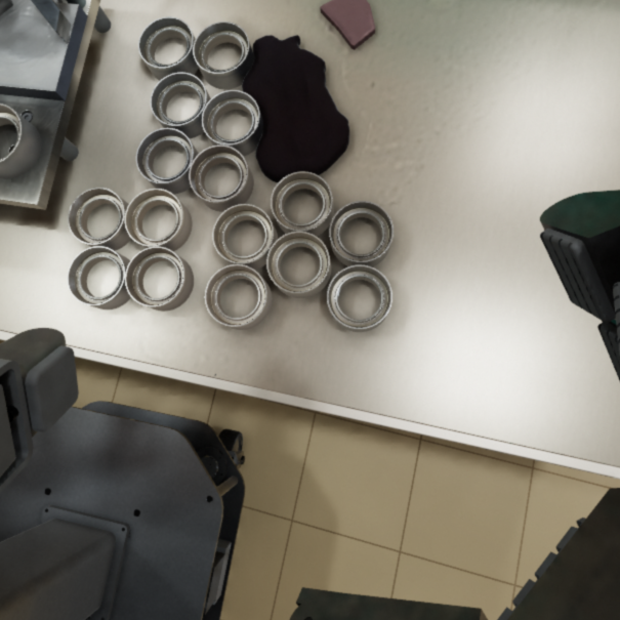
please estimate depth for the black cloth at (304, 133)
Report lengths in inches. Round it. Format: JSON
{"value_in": 22}
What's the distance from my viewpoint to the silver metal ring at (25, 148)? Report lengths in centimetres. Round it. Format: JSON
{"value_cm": 50}
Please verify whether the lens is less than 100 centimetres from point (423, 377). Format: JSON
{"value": true}
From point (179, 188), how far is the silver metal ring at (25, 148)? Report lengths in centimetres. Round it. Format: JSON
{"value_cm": 16}
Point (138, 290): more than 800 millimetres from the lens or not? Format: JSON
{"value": false}
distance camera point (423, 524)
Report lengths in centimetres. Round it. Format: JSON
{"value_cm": 123}
